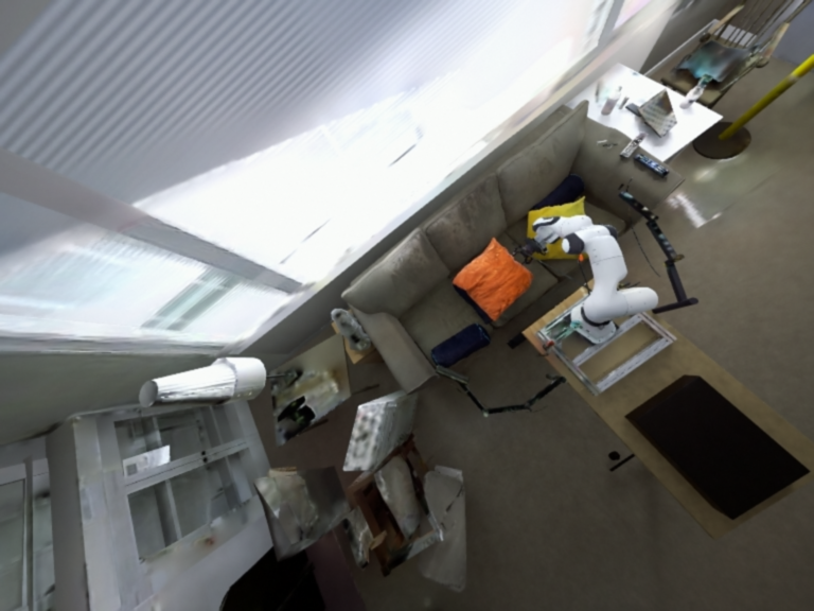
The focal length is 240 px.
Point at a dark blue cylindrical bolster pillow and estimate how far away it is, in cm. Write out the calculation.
Location: (448, 354)
Edges: (433, 360), (486, 330)
Span in pixels = sqrt((486 - 433)**2 + (360 - 330)**2) = 61 px
True span ~ 42.4 cm
Distance from the camera = focal length * true span / span in pixels = 240 * 42.4 / 61 = 166.8 cm
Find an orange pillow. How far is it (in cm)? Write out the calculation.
Location: (499, 290)
Edges: (473, 301), (513, 259)
Span in pixels = sqrt((513 - 473)**2 + (301 - 259)**2) = 58 px
True span ~ 36.2 cm
Distance from the camera = focal length * true span / span in pixels = 240 * 36.2 / 58 = 149.8 cm
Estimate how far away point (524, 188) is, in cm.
162.5
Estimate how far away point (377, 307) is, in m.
1.695
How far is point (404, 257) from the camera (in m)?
1.606
